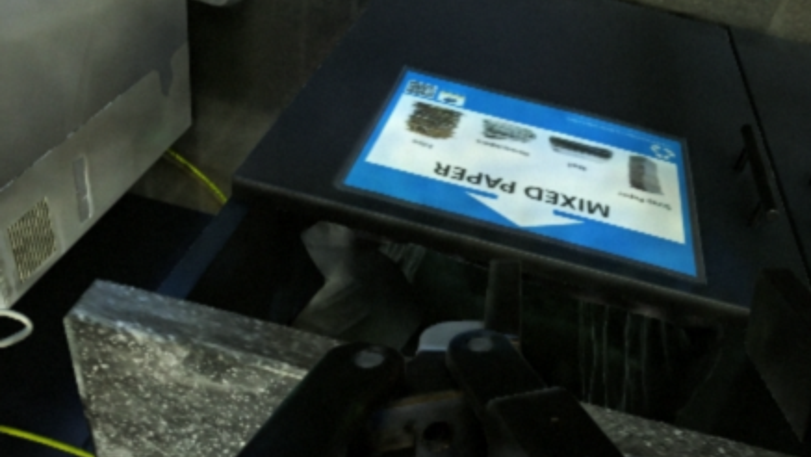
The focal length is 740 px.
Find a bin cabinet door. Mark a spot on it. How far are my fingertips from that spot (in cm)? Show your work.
Where the fingertips would meet: at (632, 295), depth ≈ 17.3 cm
Bin cabinet door: at (516, 130), depth ≈ 67.8 cm
Forward = object depth - fingertip depth = 67.8 - 17.3 = 50.5 cm
Right of the fingertips ≈ 0.1 cm
Down from the fingertips ≈ -13.4 cm
Straight-line distance = √(forward² + right² + down²) = √(50.5² + 0.1² + (-13.4)²) = 52.2 cm
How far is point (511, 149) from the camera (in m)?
0.650
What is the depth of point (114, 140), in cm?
103.3
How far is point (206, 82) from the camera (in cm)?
128.3
